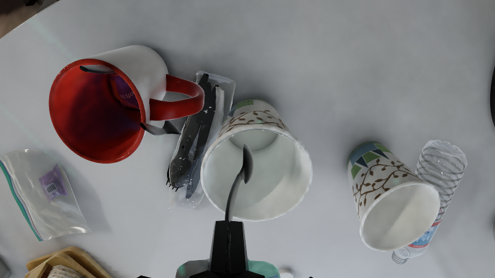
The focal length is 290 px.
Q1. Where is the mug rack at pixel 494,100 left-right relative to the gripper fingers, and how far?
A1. 35.6 centimeters right

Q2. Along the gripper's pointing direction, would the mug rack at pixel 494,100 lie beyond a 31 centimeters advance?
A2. no

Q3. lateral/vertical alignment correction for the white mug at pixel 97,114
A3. 13.3 centimeters left / 3.3 centimeters up

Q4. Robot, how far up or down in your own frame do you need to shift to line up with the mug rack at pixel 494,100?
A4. 6.3 centimeters up

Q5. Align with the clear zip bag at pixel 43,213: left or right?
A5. left

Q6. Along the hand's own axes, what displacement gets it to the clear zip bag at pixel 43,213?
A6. 30.1 centimeters left / 13.4 centimeters down / 22.3 centimeters forward

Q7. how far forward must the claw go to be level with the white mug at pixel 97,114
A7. 15.1 centimeters

